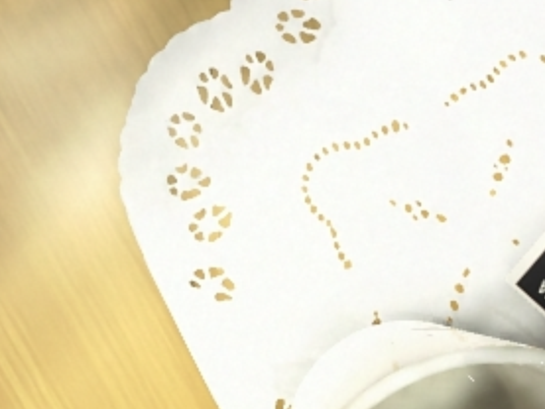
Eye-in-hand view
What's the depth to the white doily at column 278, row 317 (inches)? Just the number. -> 9.9
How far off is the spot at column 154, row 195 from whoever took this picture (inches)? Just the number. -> 9.7
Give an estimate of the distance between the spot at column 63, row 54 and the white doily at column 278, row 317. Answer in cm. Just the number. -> 11.1
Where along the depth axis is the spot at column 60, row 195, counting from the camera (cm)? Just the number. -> 24.8
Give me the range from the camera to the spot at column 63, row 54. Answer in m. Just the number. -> 0.247
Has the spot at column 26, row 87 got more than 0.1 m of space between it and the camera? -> yes
